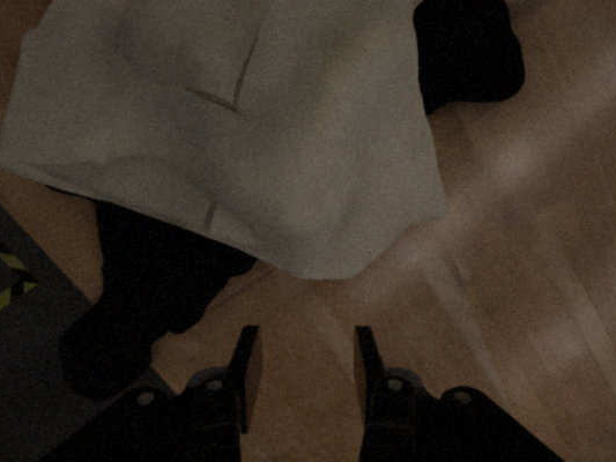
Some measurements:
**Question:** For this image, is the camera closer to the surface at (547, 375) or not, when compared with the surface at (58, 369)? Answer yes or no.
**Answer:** Yes

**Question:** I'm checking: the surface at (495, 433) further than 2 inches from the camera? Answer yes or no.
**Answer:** Yes

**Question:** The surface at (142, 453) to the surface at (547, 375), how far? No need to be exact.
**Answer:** Somewhere around 19 inches.

